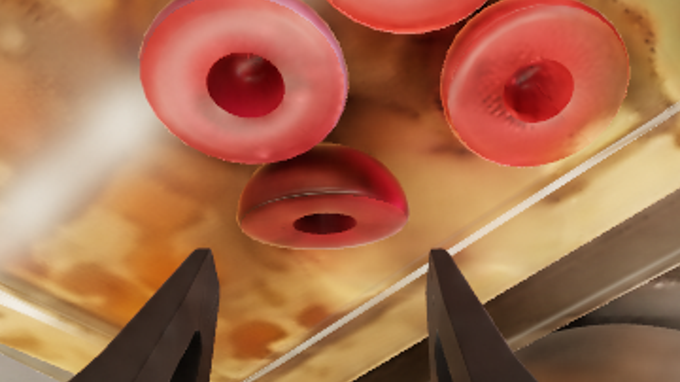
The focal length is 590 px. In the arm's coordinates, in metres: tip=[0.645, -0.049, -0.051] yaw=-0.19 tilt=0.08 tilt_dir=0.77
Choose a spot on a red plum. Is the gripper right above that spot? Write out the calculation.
Red plum: at (265, 53)
Going straight down, the gripper lands at: (322, 234)
Gap right in the picture ≈ -0.008 m
Gap up in the picture ≈ 0.045 m
Picture right, in the arm's axes = (cos(yaw), sin(yaw)) = (cos(-0.19), sin(-0.19)) = (0.982, -0.189)
Picture up, in the arm's axes = (-sin(yaw), cos(yaw)) = (0.189, 0.982)
Move = gap right × picture right + gap up × picture up = -0.008 × (0.982, -0.189) + 0.045 × (0.189, 0.982) = (0.001, 0.046) m
Goal = tip + move = (0.645, -0.049) + (0.001, 0.046) = (0.646, -0.003) m
Distance to move = √(0.001² + 0.046²) = 0.046 m
Lined up (within 0.02 m)? 0.046 ≥ 0.02, so no
